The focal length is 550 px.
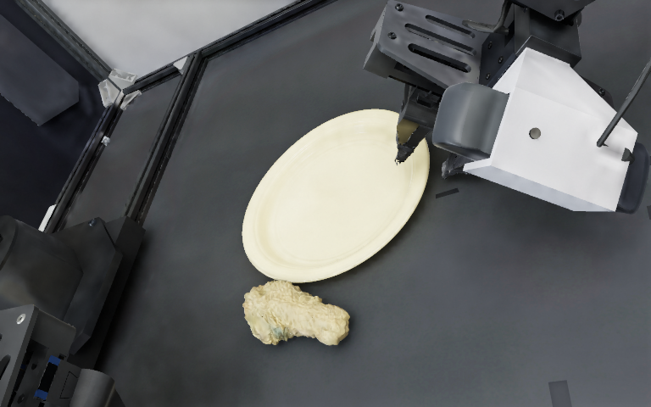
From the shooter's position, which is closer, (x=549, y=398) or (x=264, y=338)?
(x=549, y=398)

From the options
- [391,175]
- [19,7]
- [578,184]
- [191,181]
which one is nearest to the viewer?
[578,184]

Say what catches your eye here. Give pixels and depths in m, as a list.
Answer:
- fried chicken drumstick [271,321]: 0.389 m
- oval plate [336,192]: 0.476 m

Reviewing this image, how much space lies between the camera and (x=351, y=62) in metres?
0.594

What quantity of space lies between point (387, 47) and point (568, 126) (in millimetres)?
112

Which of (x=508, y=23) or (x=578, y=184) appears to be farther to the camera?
(x=508, y=23)

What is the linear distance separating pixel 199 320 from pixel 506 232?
26.3 cm

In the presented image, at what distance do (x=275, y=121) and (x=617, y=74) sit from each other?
0.334m

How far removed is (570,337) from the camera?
0.994 feet

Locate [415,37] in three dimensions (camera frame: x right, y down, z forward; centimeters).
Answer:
(5.0, -9.2, 30.7)

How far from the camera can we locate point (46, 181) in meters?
0.776

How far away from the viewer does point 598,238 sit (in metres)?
0.328

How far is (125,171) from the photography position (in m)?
0.725

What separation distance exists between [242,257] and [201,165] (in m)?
0.178

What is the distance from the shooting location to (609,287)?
308mm

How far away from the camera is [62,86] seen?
2.664 ft

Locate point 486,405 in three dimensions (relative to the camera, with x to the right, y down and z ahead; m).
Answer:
(0.089, 0.111, 0.304)

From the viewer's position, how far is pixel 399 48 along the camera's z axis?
0.979ft
